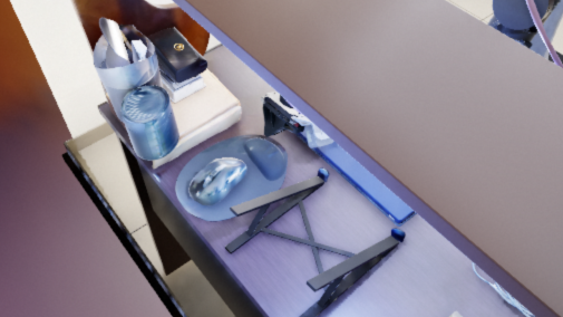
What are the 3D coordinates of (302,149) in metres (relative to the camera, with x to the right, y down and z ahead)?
(0.043, -0.019, 1.159)

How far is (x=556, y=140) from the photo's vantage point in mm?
493

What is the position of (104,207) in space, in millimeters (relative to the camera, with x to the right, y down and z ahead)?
(-622, 170, 1987)

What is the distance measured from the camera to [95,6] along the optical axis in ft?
3.499

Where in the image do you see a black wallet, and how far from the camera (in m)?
(163, 41), 1.168 m

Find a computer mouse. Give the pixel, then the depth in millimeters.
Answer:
(210, 192), 1057 millimeters

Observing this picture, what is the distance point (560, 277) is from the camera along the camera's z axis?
16.22 inches

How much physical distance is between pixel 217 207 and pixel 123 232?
3.154ft

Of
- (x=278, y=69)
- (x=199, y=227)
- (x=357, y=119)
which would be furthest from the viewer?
(x=199, y=227)

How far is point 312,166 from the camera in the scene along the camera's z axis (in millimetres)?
1130

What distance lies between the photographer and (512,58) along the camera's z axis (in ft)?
1.837

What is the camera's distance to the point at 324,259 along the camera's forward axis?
999 mm

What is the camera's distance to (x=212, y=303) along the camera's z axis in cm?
175.5

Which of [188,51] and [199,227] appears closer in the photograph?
[199,227]

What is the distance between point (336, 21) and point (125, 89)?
0.571 m

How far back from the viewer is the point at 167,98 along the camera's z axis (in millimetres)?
1033

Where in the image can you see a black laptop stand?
(326, 278)

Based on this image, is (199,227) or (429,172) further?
(199,227)

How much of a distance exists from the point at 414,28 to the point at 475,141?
157mm

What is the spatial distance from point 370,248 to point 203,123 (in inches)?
16.44
